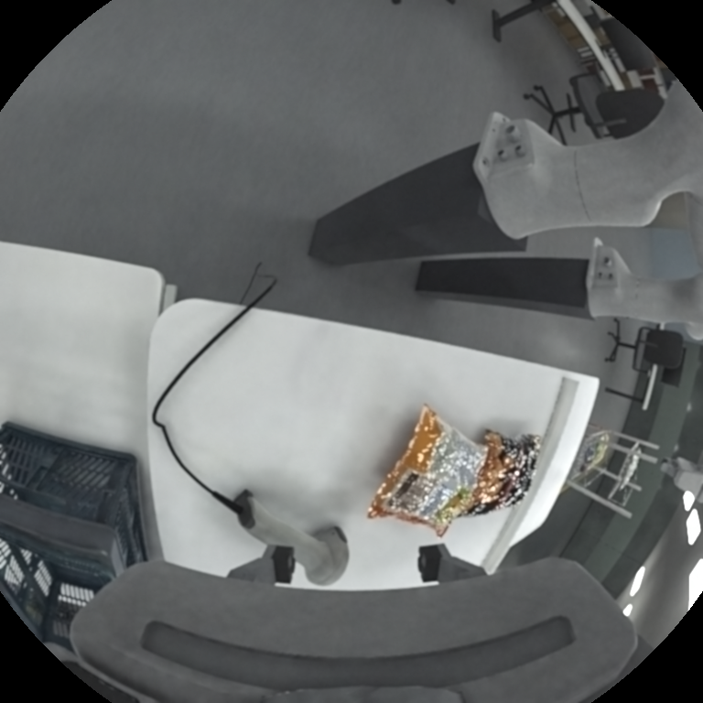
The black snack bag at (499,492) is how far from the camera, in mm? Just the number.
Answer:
432
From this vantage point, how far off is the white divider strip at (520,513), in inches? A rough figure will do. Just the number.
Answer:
24
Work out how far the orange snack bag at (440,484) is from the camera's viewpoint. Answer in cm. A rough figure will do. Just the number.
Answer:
33
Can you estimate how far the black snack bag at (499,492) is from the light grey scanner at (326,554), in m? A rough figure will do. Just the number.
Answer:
0.33
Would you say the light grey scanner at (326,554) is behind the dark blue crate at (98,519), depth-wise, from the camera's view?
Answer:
yes
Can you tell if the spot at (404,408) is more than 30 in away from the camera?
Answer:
no
